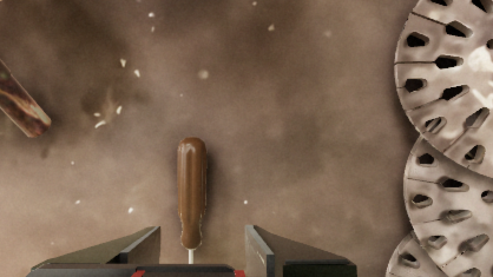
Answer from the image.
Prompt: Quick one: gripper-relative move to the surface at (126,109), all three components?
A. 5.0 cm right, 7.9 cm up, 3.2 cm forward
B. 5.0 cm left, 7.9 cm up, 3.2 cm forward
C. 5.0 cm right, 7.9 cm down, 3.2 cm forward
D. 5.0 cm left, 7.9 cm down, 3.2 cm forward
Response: B

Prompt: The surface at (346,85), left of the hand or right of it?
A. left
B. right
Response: B

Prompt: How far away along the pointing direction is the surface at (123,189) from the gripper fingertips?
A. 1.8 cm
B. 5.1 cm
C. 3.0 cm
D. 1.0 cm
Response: B

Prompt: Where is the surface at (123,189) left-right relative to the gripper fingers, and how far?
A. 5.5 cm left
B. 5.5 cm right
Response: A

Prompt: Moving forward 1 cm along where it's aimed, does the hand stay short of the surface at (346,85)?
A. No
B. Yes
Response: B

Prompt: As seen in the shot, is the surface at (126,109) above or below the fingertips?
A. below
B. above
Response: B

